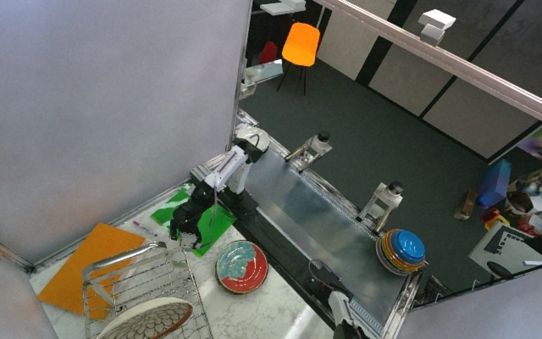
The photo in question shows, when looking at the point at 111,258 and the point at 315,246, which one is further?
the point at 315,246

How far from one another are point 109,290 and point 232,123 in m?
0.923

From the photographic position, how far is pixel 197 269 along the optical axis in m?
1.040

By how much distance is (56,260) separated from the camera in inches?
37.98

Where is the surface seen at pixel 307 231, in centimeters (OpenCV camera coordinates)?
(19.0, 32.0, 126.5)

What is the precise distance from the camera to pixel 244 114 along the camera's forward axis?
1.751m

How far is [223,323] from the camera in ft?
3.087

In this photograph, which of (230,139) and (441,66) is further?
(230,139)

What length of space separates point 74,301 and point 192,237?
1.536 ft

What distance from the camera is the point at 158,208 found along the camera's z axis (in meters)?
1.169

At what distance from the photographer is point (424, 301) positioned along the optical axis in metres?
1.171

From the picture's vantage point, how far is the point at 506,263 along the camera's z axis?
3.562ft

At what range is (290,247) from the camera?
3.902 feet

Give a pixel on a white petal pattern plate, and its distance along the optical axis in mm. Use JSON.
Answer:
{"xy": [165, 311], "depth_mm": 598}

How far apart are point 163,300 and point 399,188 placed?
1.339 meters

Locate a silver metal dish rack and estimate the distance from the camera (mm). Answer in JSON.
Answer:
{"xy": [113, 303], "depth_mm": 815}

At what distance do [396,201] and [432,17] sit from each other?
1157 millimetres

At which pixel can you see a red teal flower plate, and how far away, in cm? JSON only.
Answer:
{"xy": [241, 270], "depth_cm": 104.9}

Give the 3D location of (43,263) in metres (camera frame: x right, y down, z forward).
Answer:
(-0.892, 0.370, 0.964)

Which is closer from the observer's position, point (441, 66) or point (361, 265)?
point (441, 66)
